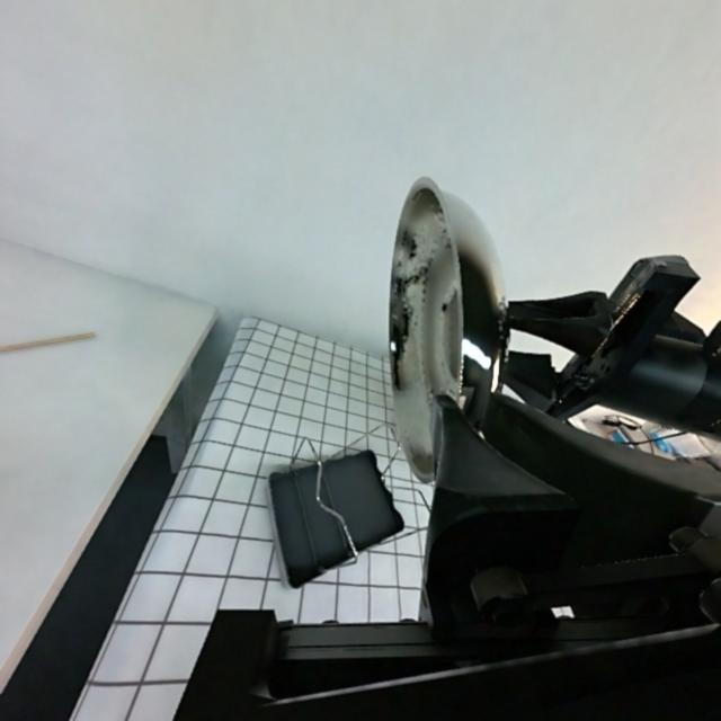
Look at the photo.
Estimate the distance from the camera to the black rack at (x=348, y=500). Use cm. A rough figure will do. 42 cm
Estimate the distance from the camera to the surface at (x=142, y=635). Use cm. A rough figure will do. 26 cm
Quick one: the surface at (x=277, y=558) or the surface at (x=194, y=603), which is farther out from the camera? the surface at (x=277, y=558)
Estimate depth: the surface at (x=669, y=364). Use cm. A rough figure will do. 15 cm
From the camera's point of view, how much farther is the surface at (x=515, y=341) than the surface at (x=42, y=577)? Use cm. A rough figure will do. 44 cm
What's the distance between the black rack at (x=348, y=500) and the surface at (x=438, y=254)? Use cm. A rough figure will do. 39 cm
